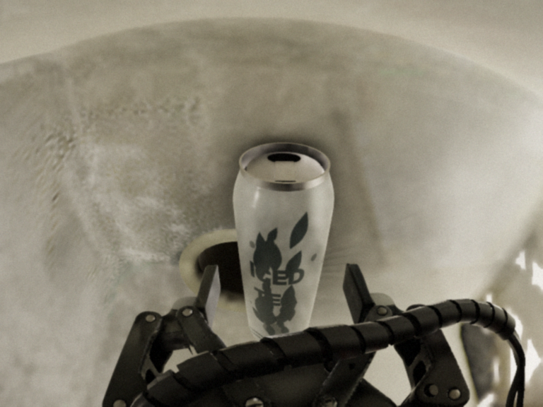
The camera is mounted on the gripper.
**Question:** I need the actual distance from the white can at pixel (274,174) to the spot at (314,211), not the on-screen one.
A) 39 millimetres B) 23 millimetres
**Answer:** B

**Question:** Compared with the spot at (425,322), is the white can at pixel (274,174) farther from the camera?
A) No B) Yes
**Answer:** B

**Question:** what depth is the spot at (314,211) at
A) 52 millimetres B) 110 millimetres
**Answer:** B

